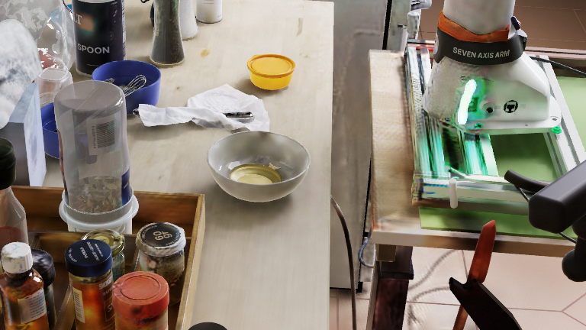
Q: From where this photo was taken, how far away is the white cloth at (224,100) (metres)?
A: Close to 1.59 m.
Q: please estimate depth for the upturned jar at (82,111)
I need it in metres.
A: Approximately 1.10 m.
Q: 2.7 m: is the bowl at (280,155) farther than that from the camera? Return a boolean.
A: False
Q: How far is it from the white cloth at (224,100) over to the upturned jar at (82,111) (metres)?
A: Around 0.51 m.
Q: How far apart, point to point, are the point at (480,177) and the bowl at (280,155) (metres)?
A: The distance is about 0.29 m.
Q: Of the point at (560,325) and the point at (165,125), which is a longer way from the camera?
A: the point at (560,325)
